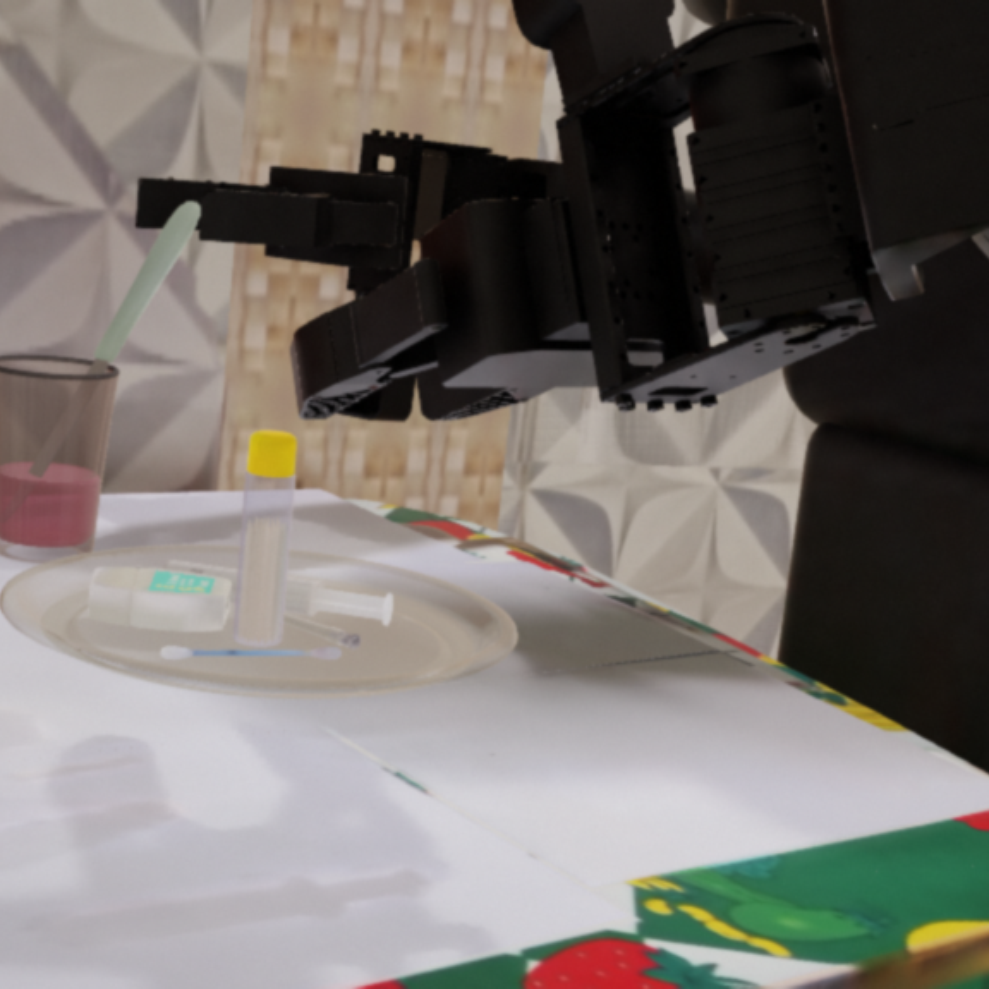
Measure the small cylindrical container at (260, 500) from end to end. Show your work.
True span ≈ 7.7 cm
Edge pixels: (256, 647), (270, 477)
Apparent span = √((270 − 256)² + (647 − 477)²) = 171 px
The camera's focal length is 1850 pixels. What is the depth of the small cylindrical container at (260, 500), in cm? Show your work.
Depth = focal length × true span / apparent span = 1850 × 7.7 / 171 = 83.3 cm
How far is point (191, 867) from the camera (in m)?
0.598
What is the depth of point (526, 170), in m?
1.154
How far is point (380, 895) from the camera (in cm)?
59.2
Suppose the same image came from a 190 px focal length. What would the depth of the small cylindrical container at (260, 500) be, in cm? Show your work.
Depth = focal length × true span / apparent span = 190 × 7.7 / 171 = 8.6 cm
